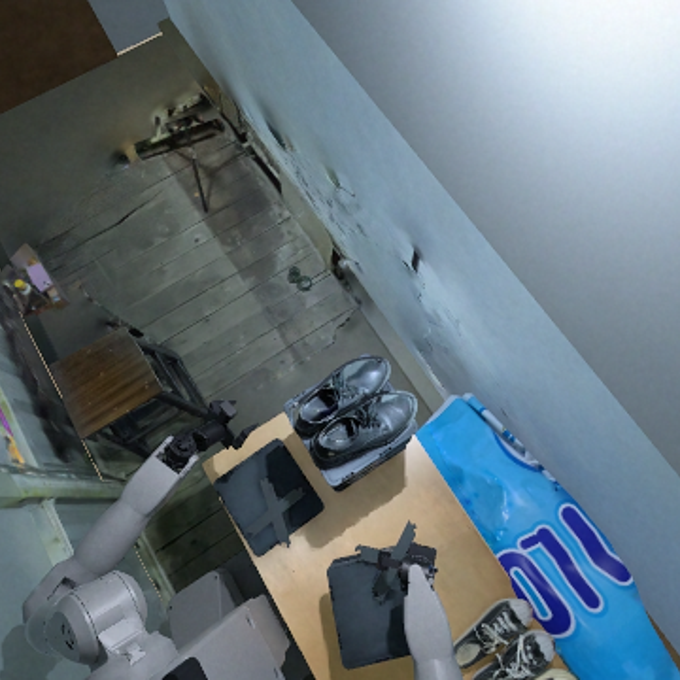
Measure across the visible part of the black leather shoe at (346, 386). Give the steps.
Real span ≈ 29.0 cm
Edge pixels: (290, 424), (387, 360)
Span in pixels = √((387 - 290)² + (424 - 360)²) = 116 px
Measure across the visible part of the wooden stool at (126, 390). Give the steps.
Real span ≈ 42.4 cm
Edge pixels: (99, 340), (149, 432)
Span in pixels = √((149 - 99)² + (432 - 340)²) = 105 px
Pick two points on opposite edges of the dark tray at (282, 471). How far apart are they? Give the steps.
Real span ≈ 24.5 cm
Edge pixels: (234, 519), (304, 473)
Span in pixels = √((304 - 234)² + (519 - 473)²) = 84 px
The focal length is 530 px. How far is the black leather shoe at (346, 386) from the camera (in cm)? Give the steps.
Depth = focal length · real span / span in pixels = 530 · 29.0 / 116 = 132.5 cm
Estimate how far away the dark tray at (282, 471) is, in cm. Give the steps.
Depth = focal length · real span / span in pixels = 530 · 24.5 / 84 = 154.6 cm
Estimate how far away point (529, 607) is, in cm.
147.9
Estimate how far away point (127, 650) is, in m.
0.836
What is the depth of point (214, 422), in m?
1.383
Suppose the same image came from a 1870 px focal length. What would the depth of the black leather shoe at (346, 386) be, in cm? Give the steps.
Depth = focal length · real span / span in pixels = 1870 · 29.0 / 116 = 467.5 cm
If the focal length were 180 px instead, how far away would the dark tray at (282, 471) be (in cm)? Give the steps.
Depth = focal length · real span / span in pixels = 180 · 24.5 / 84 = 52.5 cm
